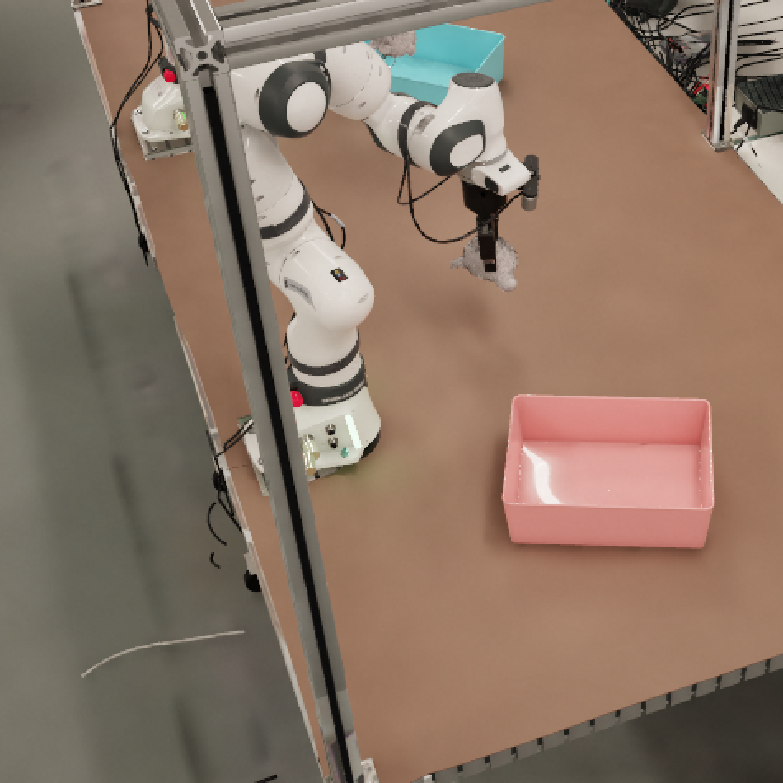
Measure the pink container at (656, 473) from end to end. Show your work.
Real size ≈ 32.9 cm
Edge pixels: (506, 468), (713, 473)
Size in pixels = √((713 − 506)² + (473 − 468)²) = 207 px
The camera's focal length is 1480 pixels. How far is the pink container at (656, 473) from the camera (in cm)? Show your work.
Depth = focal length × real size / size in pixels = 1480 × 32.9 / 207 = 235.2 cm
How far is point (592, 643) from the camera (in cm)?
218.7
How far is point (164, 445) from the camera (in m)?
3.560
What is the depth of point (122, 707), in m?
3.013
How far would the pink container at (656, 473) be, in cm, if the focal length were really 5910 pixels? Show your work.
Depth = focal length × real size / size in pixels = 5910 × 32.9 / 207 = 939.3 cm
